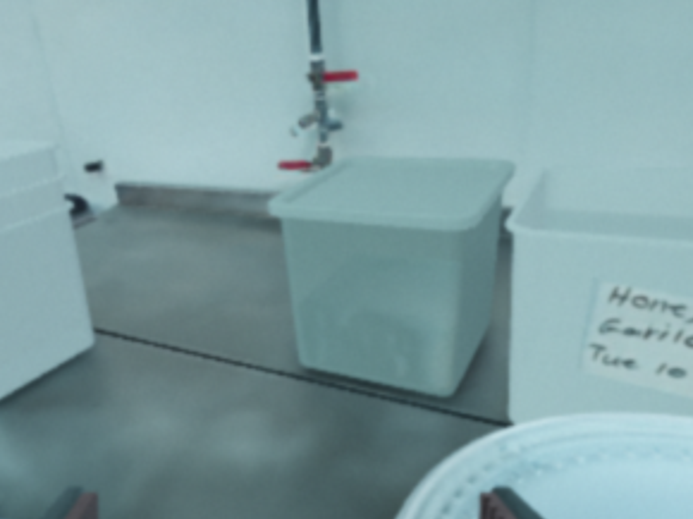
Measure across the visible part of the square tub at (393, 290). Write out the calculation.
Actual size ≈ 26.5 cm
Edges: (294, 315), (492, 292)
Size in pixels = √((492 − 294)² + (315 − 292)²) = 199 px
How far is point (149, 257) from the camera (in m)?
1.265
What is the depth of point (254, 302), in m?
1.011
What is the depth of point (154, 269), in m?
1.199
